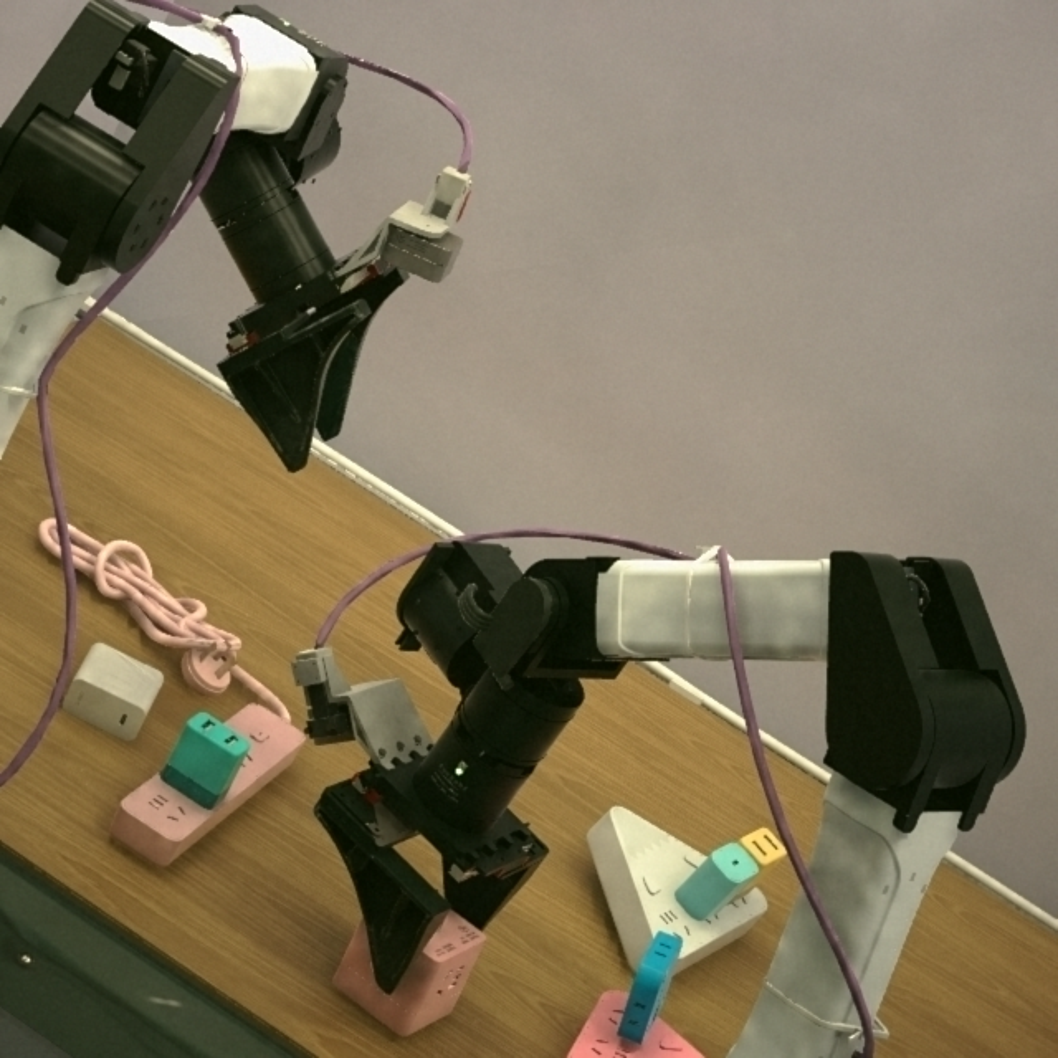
[request] Check whether the white plug adapter at (x=114, y=676) measures more than 0.33 feet from side to side. Reply YES or NO.
[reply] NO
[request] Edge to edge, how wide is the light teal plug at (x=705, y=900), in feet?
[reply] 0.1 feet
[request] How much does the light teal plug at (x=705, y=900) measure along its longest side, in feet?
[reply] 0.2 feet
